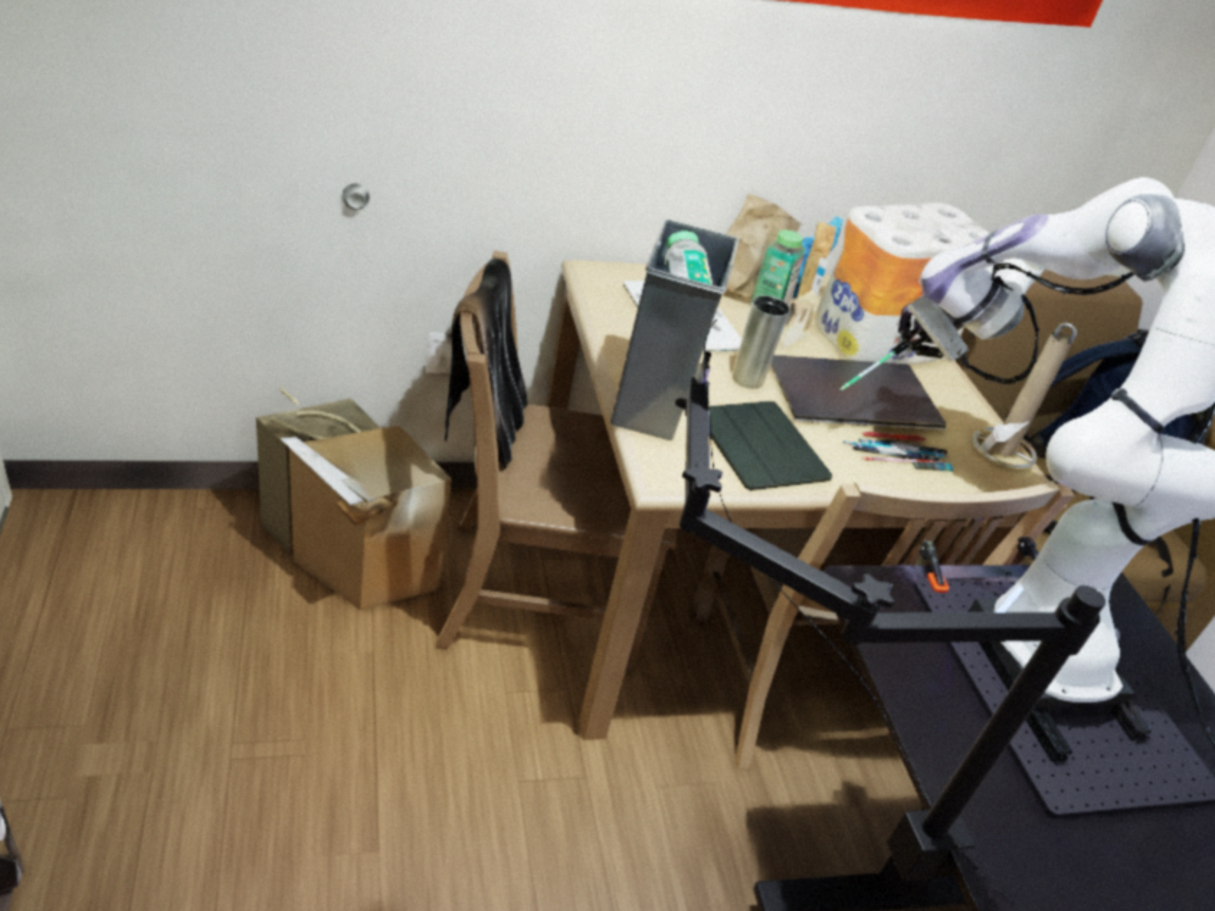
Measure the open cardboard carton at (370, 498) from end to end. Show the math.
Actual span ~ 43.8 cm
Edges: (363, 431), (381, 604)
Span in pixels = sqrt((381 - 363)**2 + (604 - 431)**2) = 174 px
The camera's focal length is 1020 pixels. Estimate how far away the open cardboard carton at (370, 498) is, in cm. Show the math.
Depth = focal length * actual span / span in pixels = 1020 * 43.8 / 174 = 256.8 cm
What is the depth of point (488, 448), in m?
2.088
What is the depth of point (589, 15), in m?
2.166
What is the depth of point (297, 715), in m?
2.279
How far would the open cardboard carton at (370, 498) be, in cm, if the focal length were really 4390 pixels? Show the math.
Depth = focal length * actual span / span in pixels = 4390 * 43.8 / 174 = 1105.1 cm
